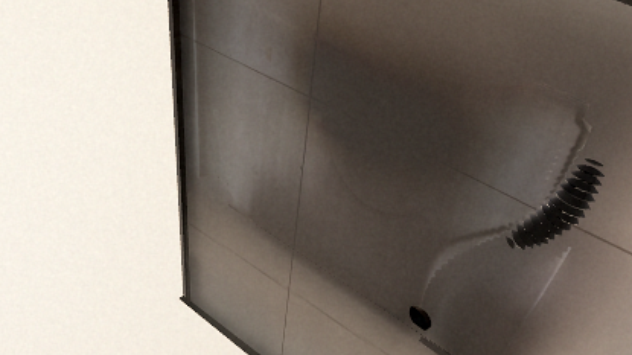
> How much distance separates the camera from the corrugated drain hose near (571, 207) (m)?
0.465 meters
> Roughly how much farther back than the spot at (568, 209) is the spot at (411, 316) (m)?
0.203 meters
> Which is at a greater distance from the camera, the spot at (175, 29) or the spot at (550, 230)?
The spot at (175, 29)
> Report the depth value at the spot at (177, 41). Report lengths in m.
0.691 meters
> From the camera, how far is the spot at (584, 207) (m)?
0.459 meters
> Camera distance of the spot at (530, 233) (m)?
0.505 meters
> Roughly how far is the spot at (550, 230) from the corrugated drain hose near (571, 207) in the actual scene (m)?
0.033 meters
